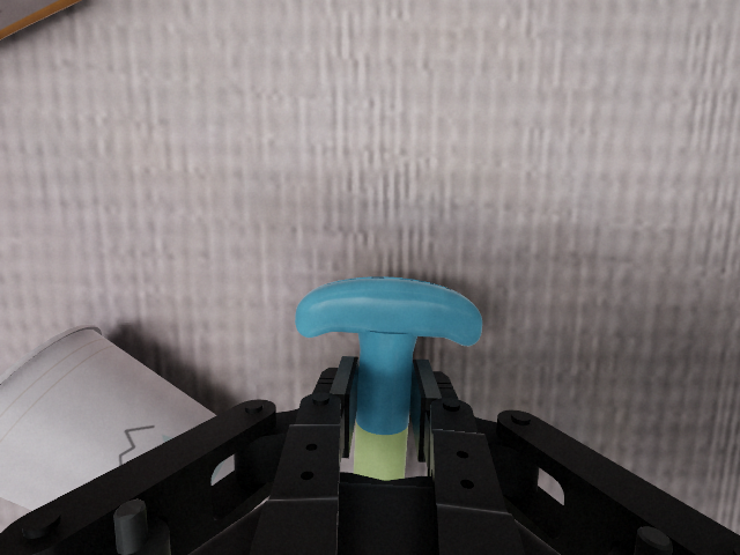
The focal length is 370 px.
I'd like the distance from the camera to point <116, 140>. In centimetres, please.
16.7
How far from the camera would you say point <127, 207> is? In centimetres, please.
17.1
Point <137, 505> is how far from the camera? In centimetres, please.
6.9
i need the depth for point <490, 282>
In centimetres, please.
17.3
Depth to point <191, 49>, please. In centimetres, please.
16.1
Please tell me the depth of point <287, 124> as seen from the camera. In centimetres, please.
16.5
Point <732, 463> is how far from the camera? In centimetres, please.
18.3
